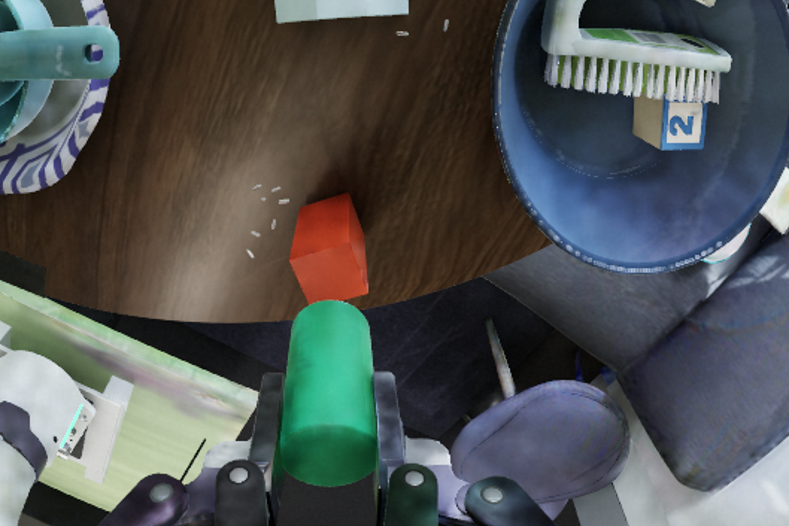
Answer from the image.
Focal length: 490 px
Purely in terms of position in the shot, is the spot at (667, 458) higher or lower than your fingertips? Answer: Lower
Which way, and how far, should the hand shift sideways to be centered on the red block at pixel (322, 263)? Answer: Left: 0.4 cm
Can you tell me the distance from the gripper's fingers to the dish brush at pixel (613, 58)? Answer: 19.6 cm
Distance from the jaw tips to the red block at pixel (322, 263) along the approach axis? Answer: 7.9 cm
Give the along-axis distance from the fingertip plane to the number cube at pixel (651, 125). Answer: 11.3 cm
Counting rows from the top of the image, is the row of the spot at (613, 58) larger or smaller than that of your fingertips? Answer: Smaller
